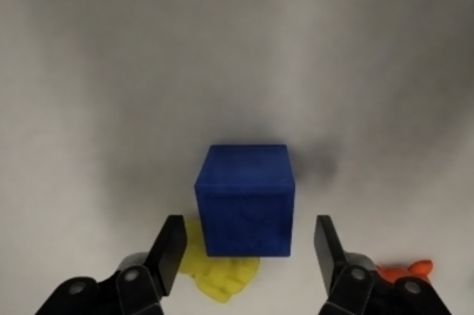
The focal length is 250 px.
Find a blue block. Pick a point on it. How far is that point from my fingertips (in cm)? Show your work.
Where the fingertips would meet: at (250, 217), depth ≈ 15.1 cm
Blue block: at (242, 198), depth ≈ 13.6 cm
Ahead = object depth - fingertip depth = 13.6 - 15.1 = -1.5 cm
Right of the fingertips ≈ -0.3 cm
Down from the fingertips ≈ -1.2 cm
Total distance = √(ahead² + right² + down²) = √((-1.5)² + (-0.3)² + (-1.2)²) = 1.9 cm
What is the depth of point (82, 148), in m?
0.178
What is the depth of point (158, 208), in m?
0.207
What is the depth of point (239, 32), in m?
0.141
